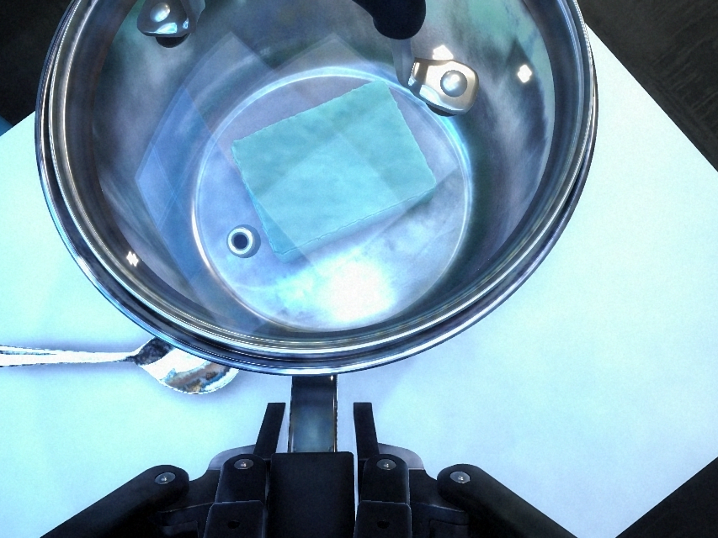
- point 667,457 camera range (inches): 10.5
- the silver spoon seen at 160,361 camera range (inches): 10.2
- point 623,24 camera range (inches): 36.4
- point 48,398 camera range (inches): 10.2
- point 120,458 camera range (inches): 10.2
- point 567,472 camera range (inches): 10.4
